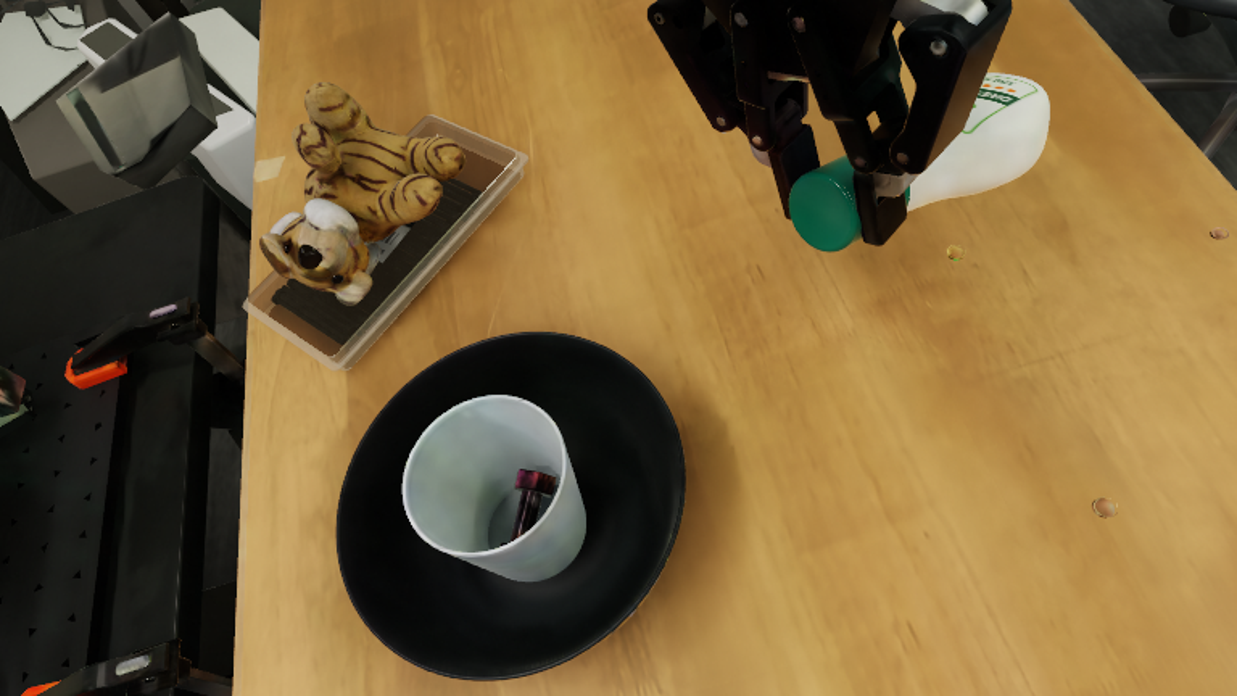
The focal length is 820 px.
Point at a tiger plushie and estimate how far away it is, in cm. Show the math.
Location: (361, 200)
Endpoints: (311, 288), (384, 130)
Apparent size = sqrt((384 - 311)**2 + (288 - 130)**2) = 174 px
Physical size ~ 11.3 cm
Depth = focal length * physical size / apparent size = 820 * 11.3 / 174 = 53.3 cm
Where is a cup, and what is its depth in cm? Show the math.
Location: (458, 474)
Endpoints: (413, 447), (586, 516)
Apparent size = sqrt((586 - 413)**2 + (516 - 447)**2) = 186 px
Physical size ~ 9.0 cm
Depth = focal length * physical size / apparent size = 820 * 9.0 / 186 = 39.7 cm
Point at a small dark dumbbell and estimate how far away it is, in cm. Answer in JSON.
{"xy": [525, 509], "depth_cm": 41.7}
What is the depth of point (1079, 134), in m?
0.497
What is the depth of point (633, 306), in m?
0.504
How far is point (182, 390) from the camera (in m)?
0.552
